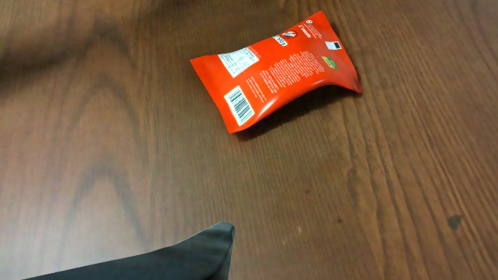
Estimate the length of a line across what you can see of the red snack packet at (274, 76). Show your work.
True size ≈ 15.4 cm
Endpoints: (213, 100), (345, 50)
Size in the image = √((345 - 213)² + (100 - 50)²) = 141 px
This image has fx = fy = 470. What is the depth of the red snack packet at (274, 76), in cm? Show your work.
Distance from the camera = focal length × true size / size in the image = 470 × 15.4 / 141 = 51.3 cm
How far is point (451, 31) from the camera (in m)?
0.537
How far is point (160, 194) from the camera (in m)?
0.421
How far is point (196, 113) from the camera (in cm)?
47.6
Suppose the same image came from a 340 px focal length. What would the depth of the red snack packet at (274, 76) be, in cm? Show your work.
Distance from the camera = focal length × true size / size in the image = 340 × 15.4 / 141 = 37.1 cm
